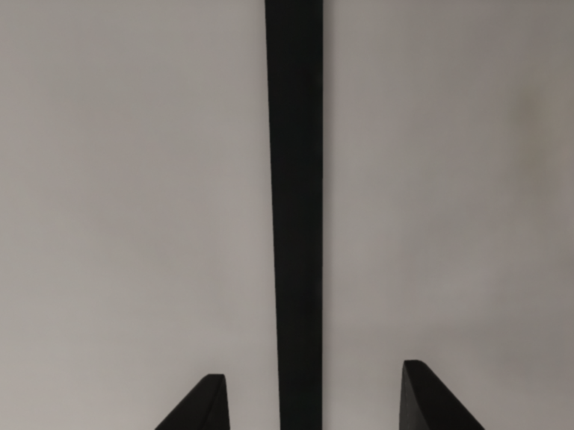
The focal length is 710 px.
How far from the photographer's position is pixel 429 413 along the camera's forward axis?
0.088 m

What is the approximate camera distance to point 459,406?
0.090m

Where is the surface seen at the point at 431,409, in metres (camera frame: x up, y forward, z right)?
(-0.024, 0.089, 0.018)

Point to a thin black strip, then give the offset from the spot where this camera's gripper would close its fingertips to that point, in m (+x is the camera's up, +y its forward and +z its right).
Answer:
(294, 112), offset (0.044, -0.008, -0.003)

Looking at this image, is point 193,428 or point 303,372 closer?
point 193,428

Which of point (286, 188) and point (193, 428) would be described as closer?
point (193, 428)

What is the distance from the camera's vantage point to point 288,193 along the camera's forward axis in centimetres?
11.2

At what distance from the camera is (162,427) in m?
0.091

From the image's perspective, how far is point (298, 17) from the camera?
0.099 m

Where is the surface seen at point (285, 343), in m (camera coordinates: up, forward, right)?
(-0.023, 0.126, 0.000)

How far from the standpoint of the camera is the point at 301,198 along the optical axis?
0.368 feet

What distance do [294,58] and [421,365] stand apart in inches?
1.91

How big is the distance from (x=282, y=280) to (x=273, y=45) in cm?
4.0

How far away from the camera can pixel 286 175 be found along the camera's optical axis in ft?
0.362

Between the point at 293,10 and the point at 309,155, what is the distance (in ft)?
0.072

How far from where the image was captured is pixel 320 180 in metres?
0.110

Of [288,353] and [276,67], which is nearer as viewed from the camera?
[276,67]
